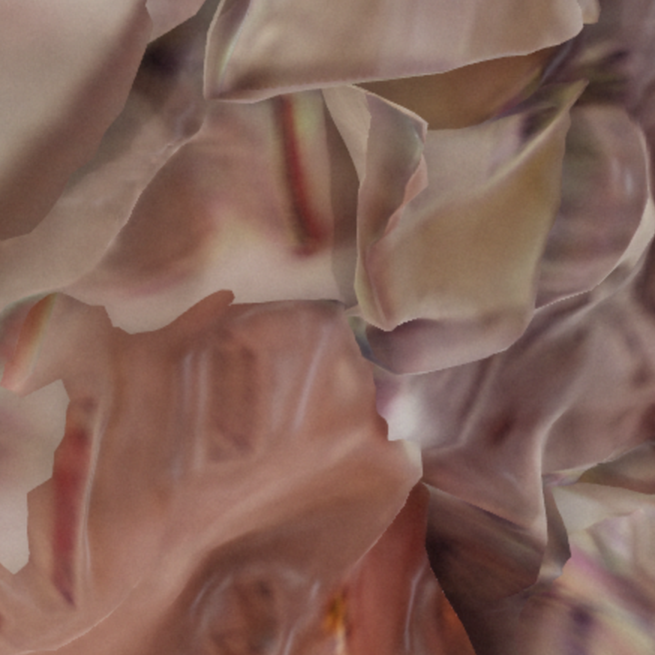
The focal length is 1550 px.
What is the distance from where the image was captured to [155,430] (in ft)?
0.697

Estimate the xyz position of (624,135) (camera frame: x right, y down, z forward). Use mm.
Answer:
(37, -24, 200)

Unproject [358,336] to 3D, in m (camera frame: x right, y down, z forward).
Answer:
(0.004, 0.001, 0.210)

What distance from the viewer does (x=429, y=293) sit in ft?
0.644

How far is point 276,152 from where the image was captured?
0.615 feet

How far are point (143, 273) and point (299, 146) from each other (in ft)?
0.082

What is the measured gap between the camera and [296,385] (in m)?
0.208

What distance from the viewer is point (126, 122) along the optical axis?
17.4 centimetres

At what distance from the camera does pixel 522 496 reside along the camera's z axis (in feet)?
0.768

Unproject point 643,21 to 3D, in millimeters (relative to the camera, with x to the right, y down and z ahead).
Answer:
(40, -39, 202)

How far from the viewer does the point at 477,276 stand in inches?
7.92

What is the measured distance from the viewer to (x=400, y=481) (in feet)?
0.742

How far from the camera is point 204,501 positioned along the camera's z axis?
0.712ft
